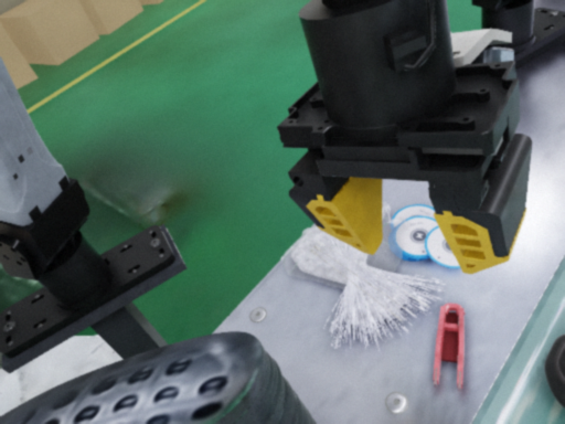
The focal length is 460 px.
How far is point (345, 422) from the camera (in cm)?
35.3
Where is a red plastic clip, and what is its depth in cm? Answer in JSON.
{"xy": [443, 352], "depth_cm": 36.7}
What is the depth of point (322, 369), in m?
0.39
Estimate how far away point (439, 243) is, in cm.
43.9
